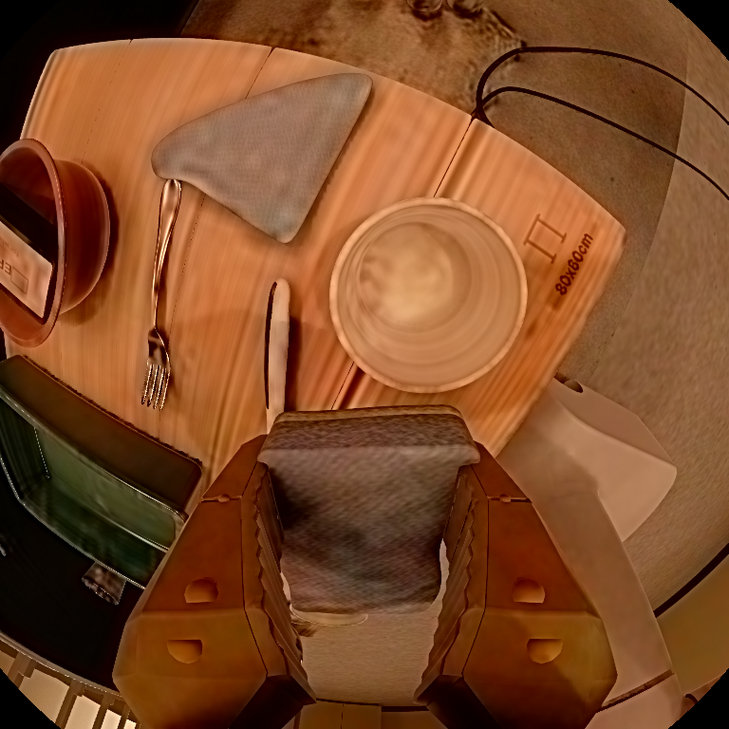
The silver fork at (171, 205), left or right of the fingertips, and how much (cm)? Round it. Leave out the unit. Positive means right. -14
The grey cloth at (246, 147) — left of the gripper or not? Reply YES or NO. YES
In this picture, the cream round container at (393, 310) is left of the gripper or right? right
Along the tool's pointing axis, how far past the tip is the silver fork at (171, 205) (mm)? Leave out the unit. 126
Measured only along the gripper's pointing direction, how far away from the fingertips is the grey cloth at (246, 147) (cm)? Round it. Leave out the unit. 12
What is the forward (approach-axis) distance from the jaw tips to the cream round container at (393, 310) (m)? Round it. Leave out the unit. 0.12
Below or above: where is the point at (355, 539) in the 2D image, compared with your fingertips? below
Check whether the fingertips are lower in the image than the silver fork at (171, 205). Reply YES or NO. YES
